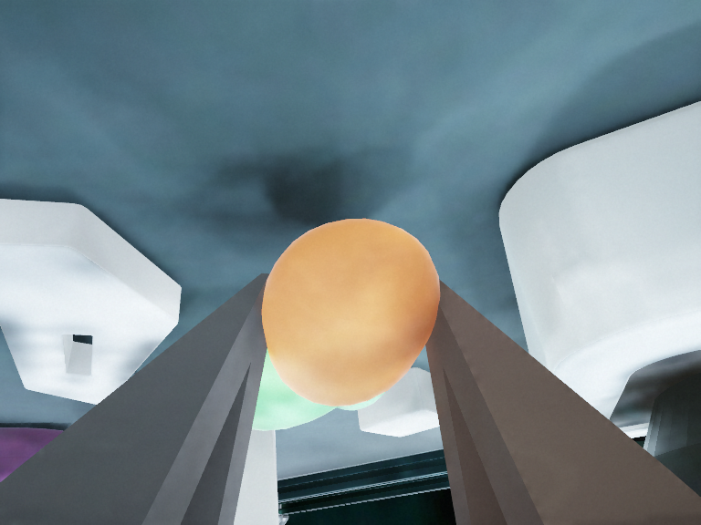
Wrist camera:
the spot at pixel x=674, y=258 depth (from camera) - 85 millimeters.
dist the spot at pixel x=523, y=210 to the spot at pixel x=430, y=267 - 45 millimeters.
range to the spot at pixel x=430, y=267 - 76 millimeters.
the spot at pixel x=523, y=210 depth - 109 millimeters.
